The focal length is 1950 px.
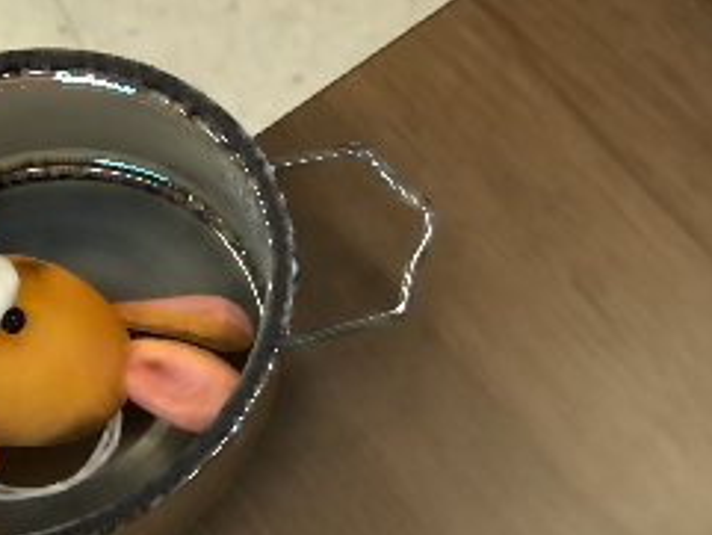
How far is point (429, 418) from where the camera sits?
1.106ft

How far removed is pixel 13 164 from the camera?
36.9 cm

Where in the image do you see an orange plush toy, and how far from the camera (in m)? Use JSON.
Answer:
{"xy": [19, 335], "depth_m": 0.320}

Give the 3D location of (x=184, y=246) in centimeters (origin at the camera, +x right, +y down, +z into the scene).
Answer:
(-3.2, -0.4, 35.9)

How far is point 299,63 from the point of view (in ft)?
4.109

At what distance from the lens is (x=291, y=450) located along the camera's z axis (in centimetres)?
33.7

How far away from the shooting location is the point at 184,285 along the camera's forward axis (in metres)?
0.355

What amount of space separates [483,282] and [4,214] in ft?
0.300

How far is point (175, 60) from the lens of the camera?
126.4cm

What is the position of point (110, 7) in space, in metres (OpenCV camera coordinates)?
(-0.163, -0.173, 1.292)

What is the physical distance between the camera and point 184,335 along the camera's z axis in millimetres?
337

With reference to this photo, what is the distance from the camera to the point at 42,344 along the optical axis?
0.321m

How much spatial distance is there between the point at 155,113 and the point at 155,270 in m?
0.029

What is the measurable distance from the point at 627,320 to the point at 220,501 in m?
0.078
